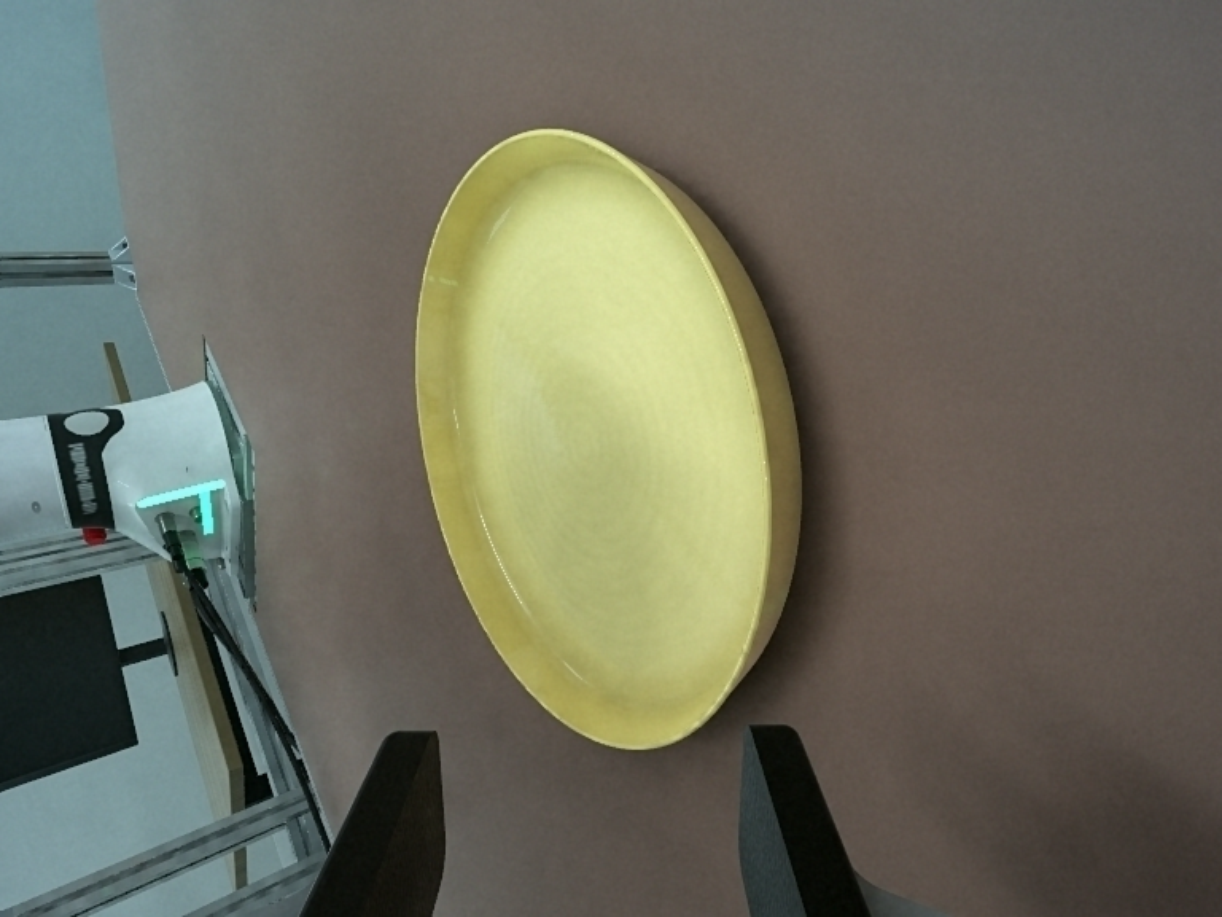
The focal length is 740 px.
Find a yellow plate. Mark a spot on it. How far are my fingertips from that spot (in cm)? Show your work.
Where the fingertips would meet: at (591, 785), depth: about 9.7 cm
Yellow plate: at (581, 351), depth: about 22.9 cm
Forward = object depth - fingertip depth = 22.9 - 9.7 = 13.2 cm
Right of the fingertips: about -0.7 cm
Down from the fingertips: about -7.7 cm
Distance = sqrt(forward^2 + right^2 + down^2) = sqrt(13.2^2 + (-0.7)^2 + (-7.7)^2) = 15.3 cm
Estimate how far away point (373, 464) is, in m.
0.418
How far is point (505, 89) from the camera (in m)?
0.244
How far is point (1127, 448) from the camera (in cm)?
11.9
